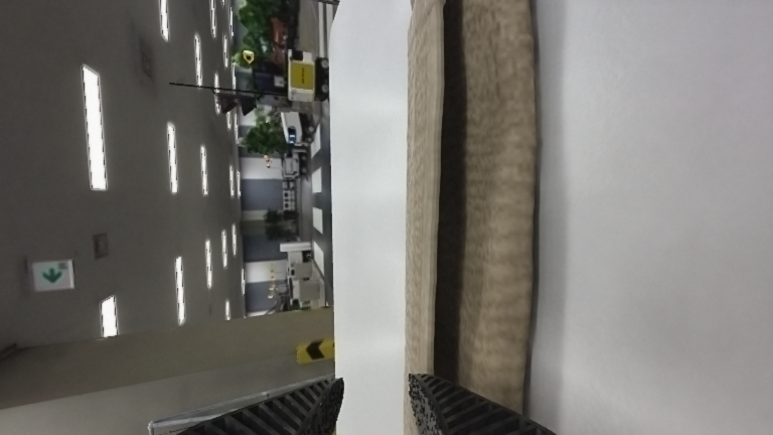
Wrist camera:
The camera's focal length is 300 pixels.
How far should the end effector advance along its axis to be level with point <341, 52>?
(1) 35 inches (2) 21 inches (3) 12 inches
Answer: 3
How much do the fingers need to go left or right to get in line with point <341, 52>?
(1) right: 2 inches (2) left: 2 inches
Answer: 2
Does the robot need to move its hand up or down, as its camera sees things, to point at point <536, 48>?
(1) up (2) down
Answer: 1
